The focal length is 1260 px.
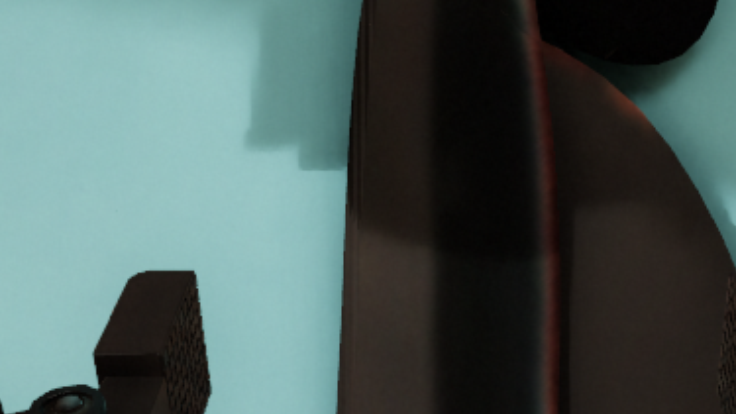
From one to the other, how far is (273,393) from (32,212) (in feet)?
0.16

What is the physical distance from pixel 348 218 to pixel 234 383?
0.04 meters

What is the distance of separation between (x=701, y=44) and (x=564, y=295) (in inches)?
1.95

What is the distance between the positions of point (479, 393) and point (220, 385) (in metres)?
0.05

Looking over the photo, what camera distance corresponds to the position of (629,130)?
0.20 meters

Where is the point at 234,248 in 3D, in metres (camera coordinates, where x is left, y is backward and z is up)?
(0.022, -0.210, -0.007)

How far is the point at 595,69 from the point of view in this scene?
0.673ft

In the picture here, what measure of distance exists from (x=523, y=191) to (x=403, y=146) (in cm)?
1.9

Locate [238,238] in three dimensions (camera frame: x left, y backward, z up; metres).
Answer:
(0.021, -0.210, -0.005)

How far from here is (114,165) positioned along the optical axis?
211 mm

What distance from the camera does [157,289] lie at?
15.1 centimetres

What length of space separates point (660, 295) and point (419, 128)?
0.04 meters

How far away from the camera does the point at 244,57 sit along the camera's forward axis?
0.688ft

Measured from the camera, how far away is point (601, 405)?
0.621 ft

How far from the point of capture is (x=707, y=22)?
202 mm

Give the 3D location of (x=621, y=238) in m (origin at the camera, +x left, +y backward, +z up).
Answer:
(-0.039, -0.191, -0.005)

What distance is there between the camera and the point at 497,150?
0.18 m

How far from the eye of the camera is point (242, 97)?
0.21 metres
